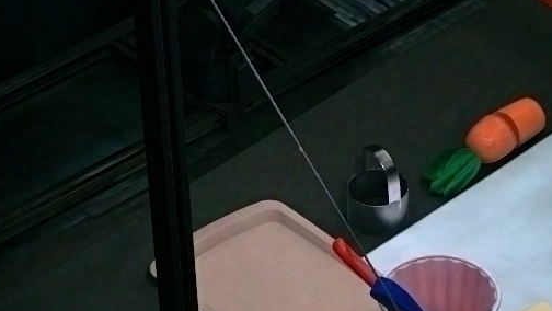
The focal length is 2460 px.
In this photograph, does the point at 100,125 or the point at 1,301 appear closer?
the point at 1,301

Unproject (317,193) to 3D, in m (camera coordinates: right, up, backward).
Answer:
(0.037, -0.034, -2.242)

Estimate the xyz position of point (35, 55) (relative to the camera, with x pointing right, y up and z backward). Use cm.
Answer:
(-24.2, 10.1, -248.3)

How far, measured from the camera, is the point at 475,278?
1991 millimetres

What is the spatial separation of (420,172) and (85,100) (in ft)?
1.12

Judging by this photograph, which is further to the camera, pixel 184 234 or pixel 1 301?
pixel 1 301

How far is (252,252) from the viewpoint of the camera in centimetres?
217.3

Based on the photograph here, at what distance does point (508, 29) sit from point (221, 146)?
1.089 ft

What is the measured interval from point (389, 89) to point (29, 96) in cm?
34.6

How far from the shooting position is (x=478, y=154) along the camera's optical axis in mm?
2245

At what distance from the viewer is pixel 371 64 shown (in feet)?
7.88

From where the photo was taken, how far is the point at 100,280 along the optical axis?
2.15 metres

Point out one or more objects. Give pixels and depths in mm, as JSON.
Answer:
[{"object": "steel biscuit cutter", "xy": [388, 216], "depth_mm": 2178}, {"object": "orange carrot", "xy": [496, 138], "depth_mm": 2243}]

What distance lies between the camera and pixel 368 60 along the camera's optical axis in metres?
2.40

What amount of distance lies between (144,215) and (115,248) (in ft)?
0.17

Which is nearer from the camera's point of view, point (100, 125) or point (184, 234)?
point (184, 234)

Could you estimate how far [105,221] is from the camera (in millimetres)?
2222

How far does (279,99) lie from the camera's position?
7.744 feet
